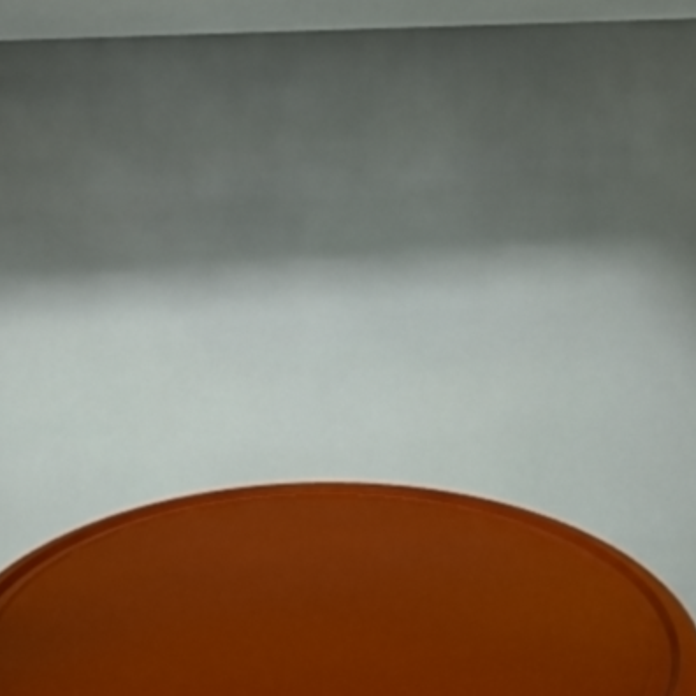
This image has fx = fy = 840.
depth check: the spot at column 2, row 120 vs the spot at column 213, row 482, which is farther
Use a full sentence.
As for the spot at column 2, row 120 and the spot at column 213, row 482, the farther away is the spot at column 213, row 482.
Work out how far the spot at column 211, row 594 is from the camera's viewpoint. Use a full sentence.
The camera sees the spot at column 211, row 594 at a depth of 9.0 cm.
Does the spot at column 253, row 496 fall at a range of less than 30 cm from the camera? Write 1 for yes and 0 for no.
1
